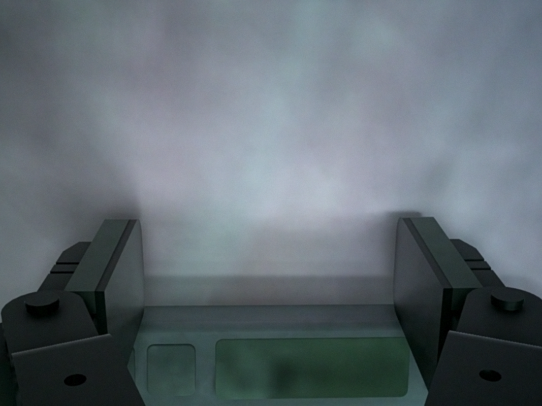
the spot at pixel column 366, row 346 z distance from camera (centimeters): 15.5
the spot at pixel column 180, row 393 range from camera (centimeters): 15.6
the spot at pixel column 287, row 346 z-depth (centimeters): 15.4
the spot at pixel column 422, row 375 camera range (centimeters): 13.4
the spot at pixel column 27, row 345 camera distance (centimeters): 10.0
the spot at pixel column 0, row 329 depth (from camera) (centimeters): 11.5
